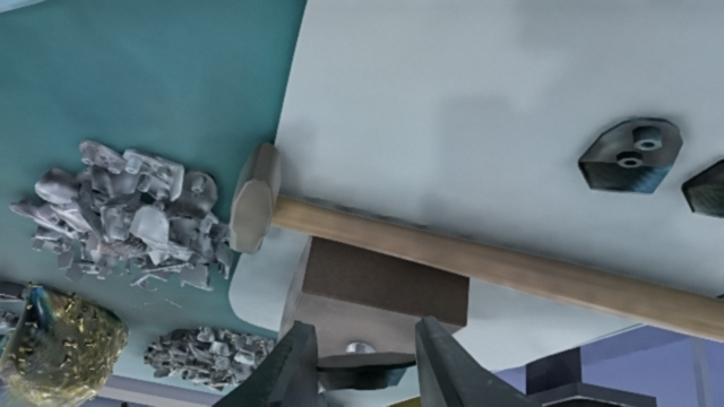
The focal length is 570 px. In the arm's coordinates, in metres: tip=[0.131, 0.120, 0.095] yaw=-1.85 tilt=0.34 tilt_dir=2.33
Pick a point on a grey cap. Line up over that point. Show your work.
Grey cap: at (103, 185)
Going straight down, the gripper lands at: (392, 78)
Offset right in the image: about -0.127 m
Offset up in the image: about -0.082 m
Image right, in the arm's axes = (cos(yaw), sin(yaw)) = (cos(-1.85), sin(-1.85)) = (-0.276, -0.961)
Image up, in the arm's axes = (-sin(yaw), cos(yaw)) = (0.961, -0.276)
Move = offset right * image right + offset up * image up = -0.127 * (-0.276, -0.961) + (-0.082) * (0.961, -0.276) = (-0.044, 0.145) m
Goal = tip + move = (0.131, 0.120) + (-0.044, 0.145) = (0.087, 0.265) m
Length of the move = sqrt((-0.044)^2 + 0.145^2) = 0.152 m
Lined up to begin with (within 0.02 m)? 0.152 >= 0.02, so no
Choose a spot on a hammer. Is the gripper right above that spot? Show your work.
Hammer: at (248, 226)
Going straight down, the gripper lands at: (392, 78)
Offset right in the image: about -0.060 m
Offset up in the image: about -0.086 m
Image right, in the arm's axes = (cos(yaw), sin(yaw)) = (cos(-1.85), sin(-1.85)) = (-0.276, -0.961)
Image up, in the arm's axes = (-sin(yaw), cos(yaw)) = (0.961, -0.276)
Move = offset right * image right + offset up * image up = -0.060 * (-0.276, -0.961) + (-0.086) * (0.961, -0.276) = (-0.066, 0.081) m
Goal = tip + move = (0.131, 0.120) + (-0.066, 0.081) = (0.065, 0.201) m
Length of the move = sqrt((-0.066)^2 + 0.081^2) = 0.104 m
Lined up (within 0.02 m)? 0.104 >= 0.02, so no
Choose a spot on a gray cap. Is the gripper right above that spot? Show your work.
Gray cap: at (263, 341)
Going straight down, the gripper lands at: (392, 78)
Offset right in the image: about -0.107 m
Offset up in the image: about -0.367 m
Image right, in the arm's axes = (cos(yaw), sin(yaw)) = (cos(-1.85), sin(-1.85)) = (-0.276, -0.961)
Image up, in the arm's axes = (-sin(yaw), cos(yaw)) = (0.961, -0.276)
Move = offset right * image right + offset up * image up = -0.107 * (-0.276, -0.961) + (-0.367) * (0.961, -0.276) = (-0.323, 0.204) m
Goal = tip + move = (0.131, 0.120) + (-0.323, 0.204) = (-0.192, 0.324) m
Length of the move = sqrt((-0.323)^2 + 0.204^2) = 0.382 m
Lined up (within 0.02 m)? 0.382 >= 0.02, so no
